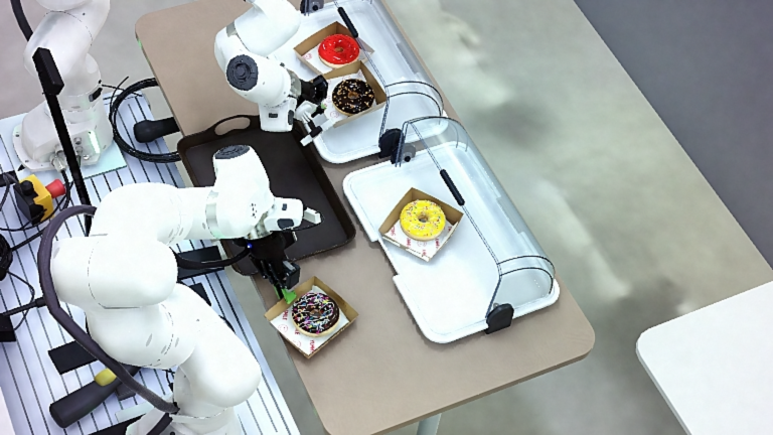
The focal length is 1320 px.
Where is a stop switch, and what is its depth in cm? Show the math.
Location: (34, 196)
Endpoints: (19, 208), (60, 181)
Size in the image = sqrt((60 - 19)**2 + (208 - 181)**2) = 49 px
Real size ~ 10.8 cm
Depth = focal length * real size / size in the image = 1320 * 10.8 / 49 = 290.9 cm
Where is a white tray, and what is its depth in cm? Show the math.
Location: (485, 254)
Endpoints: (399, 141), (504, 328)
Size in the image = sqrt((504 - 399)**2 + (328 - 141)**2) = 214 px
Real size ~ 46.8 cm
Depth = focal length * real size / size in the image = 1320 * 46.8 / 214 = 288.7 cm
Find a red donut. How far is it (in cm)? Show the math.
Location: (330, 58)
Endpoints: (319, 57), (357, 43)
Size in the image = sqrt((357 - 319)**2 + (57 - 43)**2) = 40 px
Real size ~ 9.5 cm
Depth = focal length * real size / size in the image = 1320 * 9.5 / 40 = 313.5 cm
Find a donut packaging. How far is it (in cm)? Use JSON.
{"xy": [438, 242], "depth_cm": 276.8}
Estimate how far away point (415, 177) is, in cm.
287.2
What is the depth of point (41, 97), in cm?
410.2
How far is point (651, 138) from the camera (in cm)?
422.4
